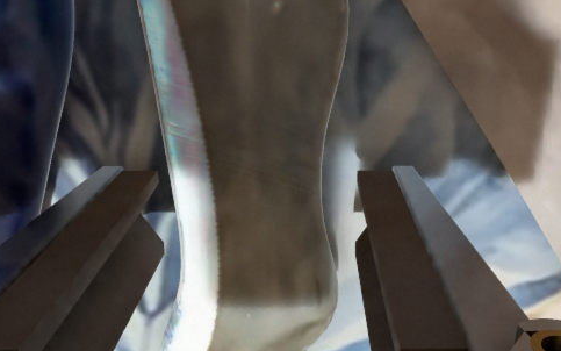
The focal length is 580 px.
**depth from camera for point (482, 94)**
0.122m

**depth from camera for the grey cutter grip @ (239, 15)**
0.104m

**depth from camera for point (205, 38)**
0.106m

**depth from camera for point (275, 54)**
0.107m

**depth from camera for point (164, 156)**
0.135m

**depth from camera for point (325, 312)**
0.138m

